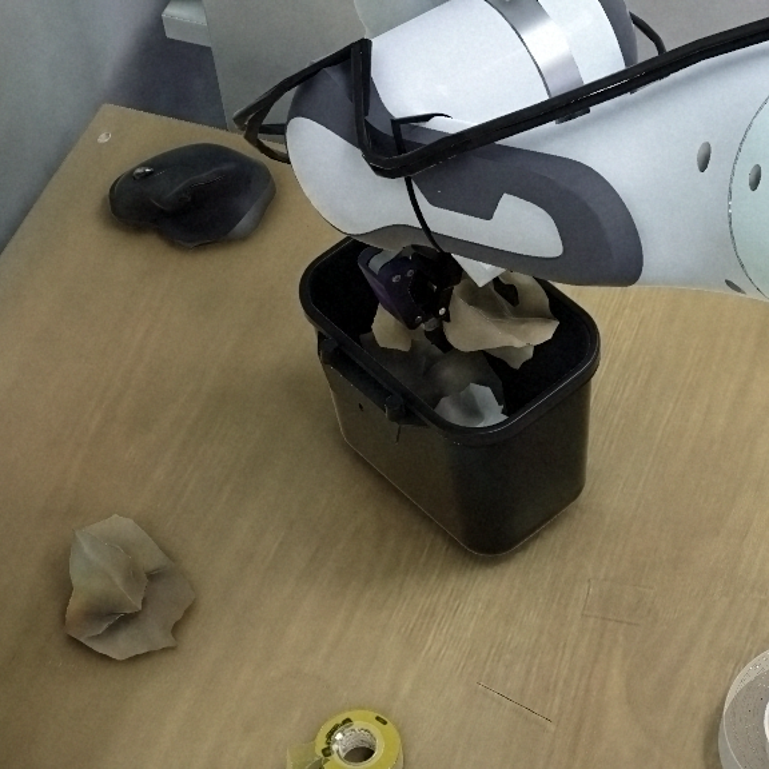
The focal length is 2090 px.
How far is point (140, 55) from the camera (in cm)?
196.4
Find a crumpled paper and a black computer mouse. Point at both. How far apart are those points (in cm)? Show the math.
Crumpled paper: pixel (122, 582), depth: about 134.4 cm
Black computer mouse: pixel (167, 186), depth: about 157.3 cm
Offset across the image: about 27.7 cm
Depth offset = 157.3 - 134.4 = 22.9 cm
Distance = sqrt(offset across the image^2 + depth offset^2) = sqrt(27.7^2 + 22.9^2) = 35.9 cm
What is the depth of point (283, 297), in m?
1.564
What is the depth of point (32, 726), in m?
1.339
